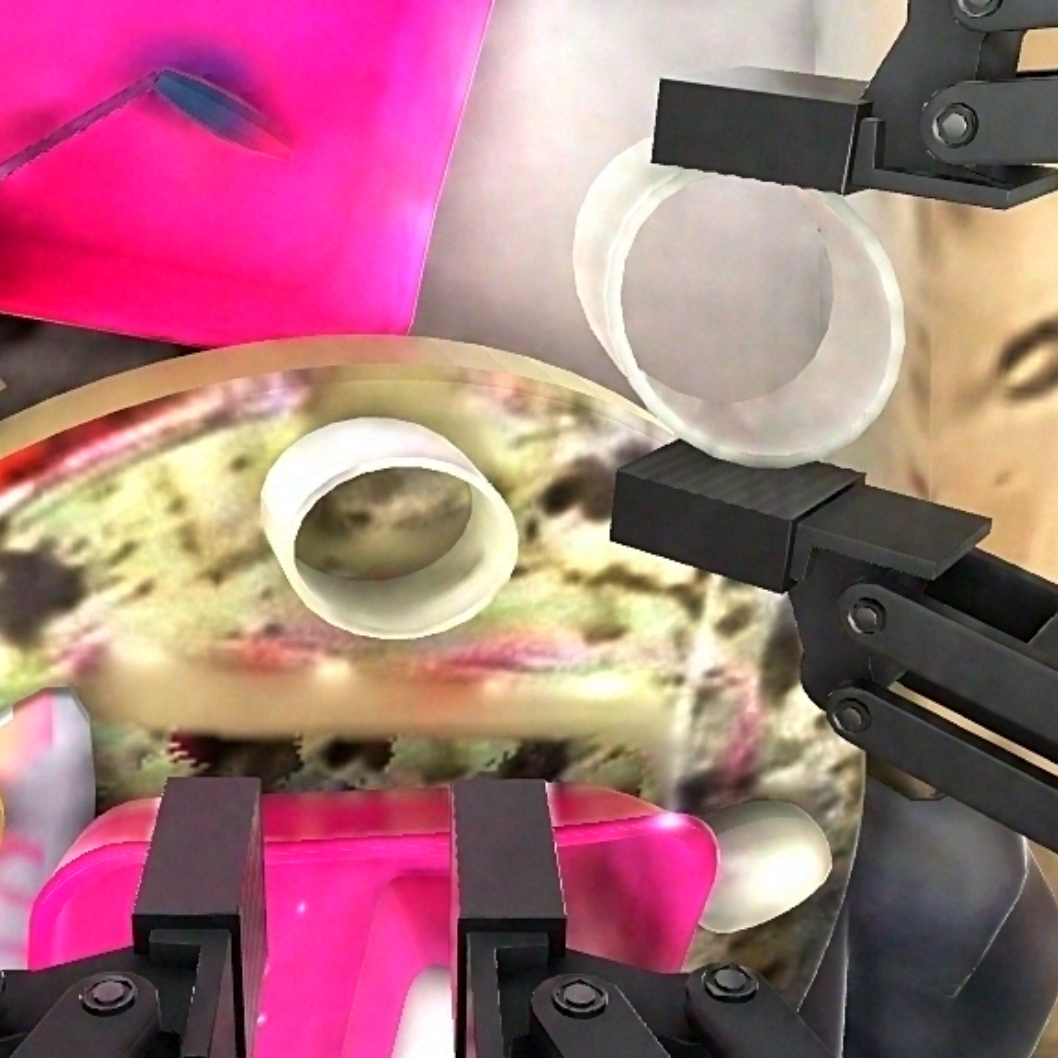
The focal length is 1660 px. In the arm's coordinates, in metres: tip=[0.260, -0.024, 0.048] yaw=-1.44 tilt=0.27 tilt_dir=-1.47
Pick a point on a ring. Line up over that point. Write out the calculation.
Ring: pixel (393, 605)
Where the gripper would land: (175, 452)
Error right in the picture: about 0.029 m
Error up in the picture: about -0.023 m
Picture right, in the arm's axes = (cos(yaw), sin(yaw)) = (cos(-1.44), sin(-1.44)) = (0.130, -0.991)
Picture up, in the arm's axes = (-sin(yaw), cos(yaw)) = (0.991, 0.130)
Move = error right * picture right + error up * picture up = 0.029 * (0.130, -0.991) + (-0.023) * (0.991, 0.130) = (-0.019, -0.032) m
Goal = tip + move = (0.260, -0.024) + (-0.019, -0.032) = (0.241, -0.056) m
Distance to move = sqrt((-0.019)^2 + (-0.032)^2) = 0.037 m
Lined up already (within 0.02 m)? 0.037 >= 0.02, so no
